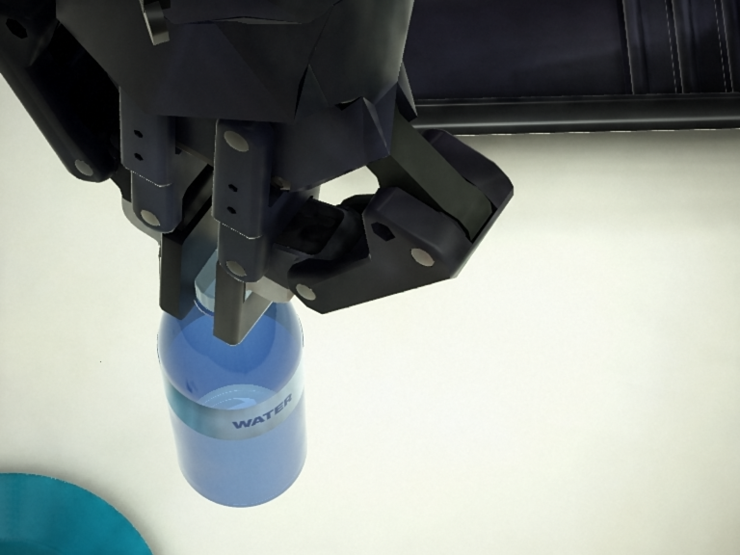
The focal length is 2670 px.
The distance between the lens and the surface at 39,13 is 0.580 m.
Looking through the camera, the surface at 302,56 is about 0.515 m away.
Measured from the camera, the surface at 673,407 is 0.863 m away.
